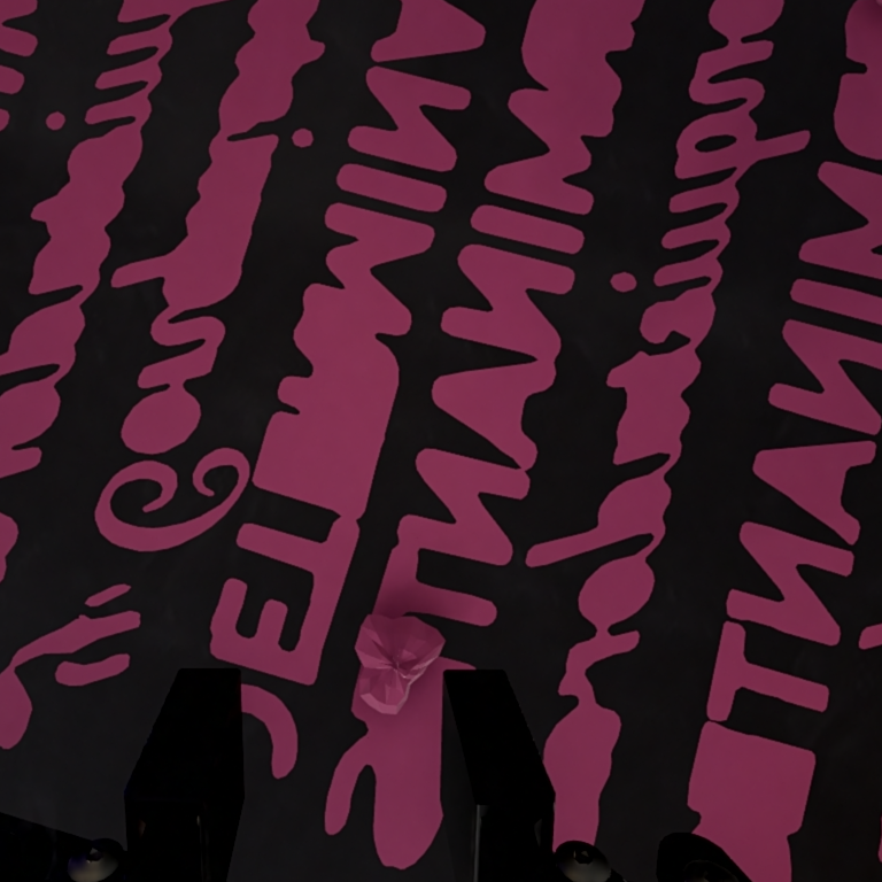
[INFO] sensor-to-crumpled pink scrap @ (393,643) distance (cm): 12.1
[INFO] the crumpled pink scrap @ (393,643) width across (cm): 1.2
